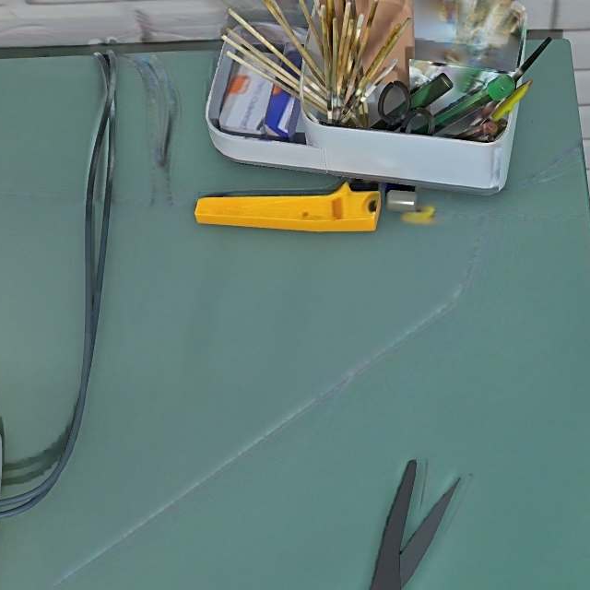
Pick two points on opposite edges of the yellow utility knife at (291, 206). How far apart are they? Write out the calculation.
True span ≈ 14.7 cm
Edge pixels: (196, 206), (380, 206)
Span in pixels = 380 − 196 = 184 px
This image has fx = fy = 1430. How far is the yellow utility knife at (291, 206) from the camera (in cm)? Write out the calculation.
Distance from the camera = focal length × true span ÷ span in pixels = 1430 × 14.7 ÷ 184 = 114.2 cm
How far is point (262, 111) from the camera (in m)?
1.13
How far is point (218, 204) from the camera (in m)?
1.13
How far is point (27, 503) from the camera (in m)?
0.99
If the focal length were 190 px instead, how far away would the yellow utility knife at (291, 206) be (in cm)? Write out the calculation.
Distance from the camera = focal length × true span ÷ span in pixels = 190 × 14.7 ÷ 184 = 15.2 cm
